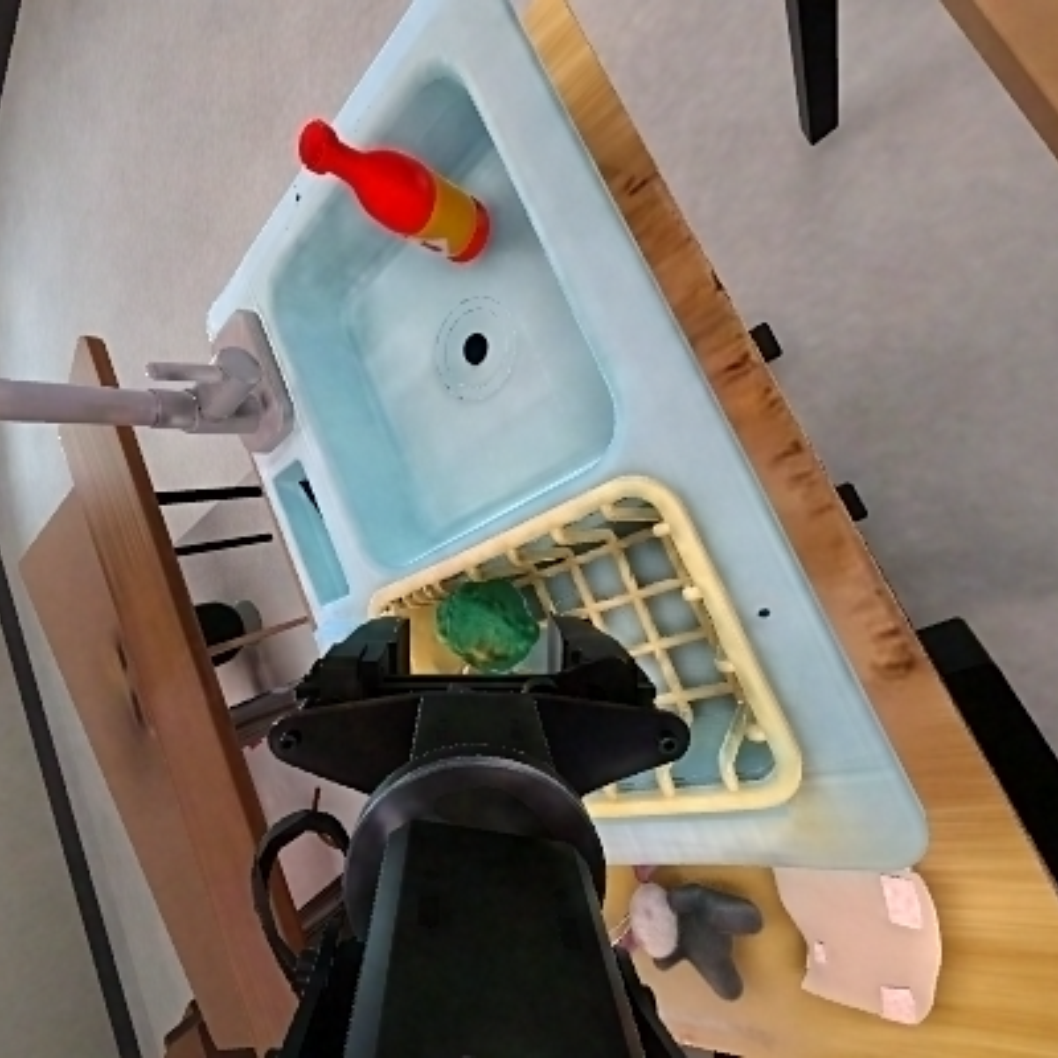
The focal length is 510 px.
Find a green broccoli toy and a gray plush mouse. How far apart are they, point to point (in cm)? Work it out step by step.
Green broccoli toy: at (503, 622), depth ~ 25.2 cm
Gray plush mouse: at (707, 924), depth ~ 27.1 cm
Difference across the image ~ 19.6 cm
Depth difference = 27.1 - 25.2 = 1.9 cm
Distance = sqrt(difference across the image**2 + depth difference**2) = sqrt(19.6**2 + 1.9**2) = 19.7 cm
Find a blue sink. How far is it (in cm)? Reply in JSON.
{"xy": [408, 400], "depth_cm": 33.7}
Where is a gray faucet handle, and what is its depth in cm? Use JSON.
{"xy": [220, 376], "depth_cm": 27.2}
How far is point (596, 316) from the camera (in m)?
0.203
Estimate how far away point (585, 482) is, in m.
0.215
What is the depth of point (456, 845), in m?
0.070
